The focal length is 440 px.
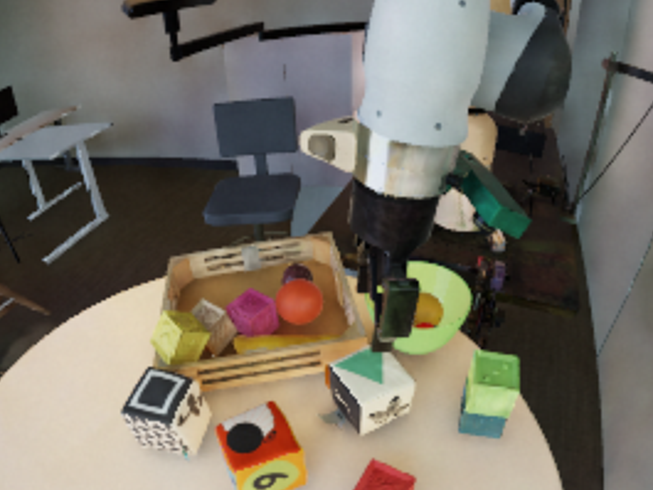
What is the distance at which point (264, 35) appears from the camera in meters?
1.024

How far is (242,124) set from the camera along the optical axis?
6.981 feet

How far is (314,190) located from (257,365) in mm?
1202

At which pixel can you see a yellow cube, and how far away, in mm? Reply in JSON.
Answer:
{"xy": [190, 341], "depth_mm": 574}

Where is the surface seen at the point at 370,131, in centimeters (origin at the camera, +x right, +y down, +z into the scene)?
(3.1, -8.4, 31.9)

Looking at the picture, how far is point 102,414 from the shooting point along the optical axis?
1.832 feet

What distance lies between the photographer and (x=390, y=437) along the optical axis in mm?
509

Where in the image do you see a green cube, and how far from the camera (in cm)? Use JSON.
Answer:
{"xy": [503, 370], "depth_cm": 45.8}

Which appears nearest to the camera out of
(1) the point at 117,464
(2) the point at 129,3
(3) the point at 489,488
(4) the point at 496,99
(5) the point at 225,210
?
(4) the point at 496,99

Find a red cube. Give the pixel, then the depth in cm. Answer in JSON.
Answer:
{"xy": [390, 486], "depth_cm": 40.4}

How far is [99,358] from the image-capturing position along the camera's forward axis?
2.148ft

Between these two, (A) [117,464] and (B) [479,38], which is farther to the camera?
(A) [117,464]

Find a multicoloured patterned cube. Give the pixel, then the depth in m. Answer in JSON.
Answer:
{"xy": [272, 449], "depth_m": 0.416}

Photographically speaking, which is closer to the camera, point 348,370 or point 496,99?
point 496,99

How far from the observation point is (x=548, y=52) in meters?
0.314

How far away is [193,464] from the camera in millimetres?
490

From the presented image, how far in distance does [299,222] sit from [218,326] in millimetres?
1182

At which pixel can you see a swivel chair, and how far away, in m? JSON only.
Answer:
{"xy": [235, 205], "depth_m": 2.001}

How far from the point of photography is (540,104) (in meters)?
0.338

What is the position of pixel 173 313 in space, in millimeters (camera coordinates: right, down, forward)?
(-214, 90, 589)

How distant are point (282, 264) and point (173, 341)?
0.303m

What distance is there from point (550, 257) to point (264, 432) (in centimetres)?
73.7
